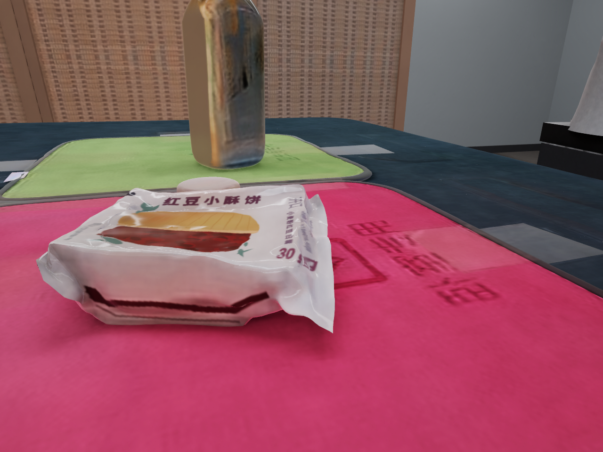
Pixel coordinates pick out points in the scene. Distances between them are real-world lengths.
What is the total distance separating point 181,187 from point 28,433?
0.571ft

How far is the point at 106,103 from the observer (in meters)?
1.072

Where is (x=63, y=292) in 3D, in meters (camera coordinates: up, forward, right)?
(-0.021, 0.130, -0.074)

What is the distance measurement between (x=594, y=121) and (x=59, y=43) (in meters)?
1.117

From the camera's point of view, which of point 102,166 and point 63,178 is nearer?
point 63,178

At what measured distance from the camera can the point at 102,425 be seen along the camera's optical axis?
0.103 metres

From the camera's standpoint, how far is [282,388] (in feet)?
0.381

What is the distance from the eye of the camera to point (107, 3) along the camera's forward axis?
39.00 inches

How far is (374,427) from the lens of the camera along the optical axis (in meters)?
0.104

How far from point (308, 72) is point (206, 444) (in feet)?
3.706

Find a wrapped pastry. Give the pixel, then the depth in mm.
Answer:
[186, 270], 135 mm

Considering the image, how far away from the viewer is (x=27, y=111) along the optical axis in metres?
1.054

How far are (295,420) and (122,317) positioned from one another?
0.239 ft

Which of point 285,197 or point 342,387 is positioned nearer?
point 342,387

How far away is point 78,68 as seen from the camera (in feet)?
3.405

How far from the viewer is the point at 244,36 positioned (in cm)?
35.2

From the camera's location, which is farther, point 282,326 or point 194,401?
point 282,326

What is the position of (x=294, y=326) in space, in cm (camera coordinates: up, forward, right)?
(-3.5, 14.5, -0.2)
